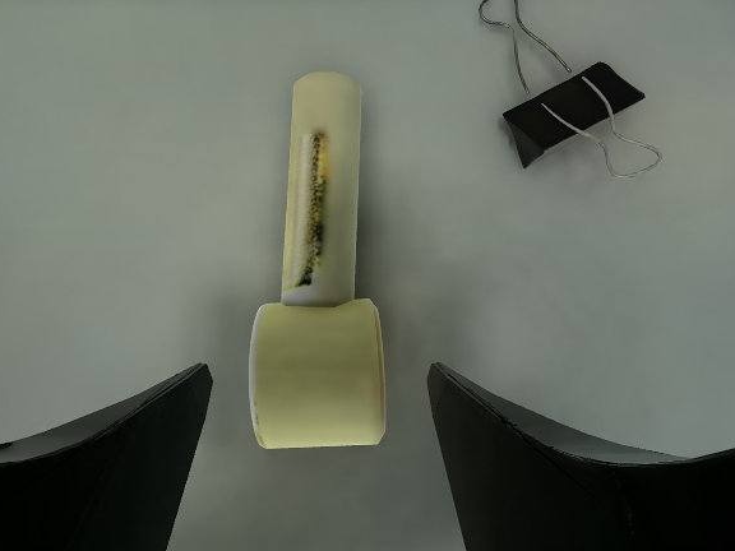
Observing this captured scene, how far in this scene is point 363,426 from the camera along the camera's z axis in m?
0.15

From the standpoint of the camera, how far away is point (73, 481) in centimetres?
6.9

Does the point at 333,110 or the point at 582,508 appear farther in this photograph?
the point at 333,110

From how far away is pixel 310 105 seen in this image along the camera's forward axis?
0.17 meters

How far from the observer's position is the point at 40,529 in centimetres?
6.2

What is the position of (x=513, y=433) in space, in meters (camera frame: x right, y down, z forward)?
(0.029, 0.032, 0.085)

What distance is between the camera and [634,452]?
7.1 cm

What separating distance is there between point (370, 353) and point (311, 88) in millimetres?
111

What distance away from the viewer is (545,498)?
0.244 ft

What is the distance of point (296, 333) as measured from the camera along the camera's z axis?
15.3 centimetres

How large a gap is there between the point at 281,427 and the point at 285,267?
63 millimetres

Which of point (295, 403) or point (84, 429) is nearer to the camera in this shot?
point (84, 429)

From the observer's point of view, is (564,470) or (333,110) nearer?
(564,470)

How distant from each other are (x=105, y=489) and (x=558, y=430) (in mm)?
91

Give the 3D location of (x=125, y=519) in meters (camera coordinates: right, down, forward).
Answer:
(-0.053, 0.054, 0.087)

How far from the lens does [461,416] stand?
0.12 meters

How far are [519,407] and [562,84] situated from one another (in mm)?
166
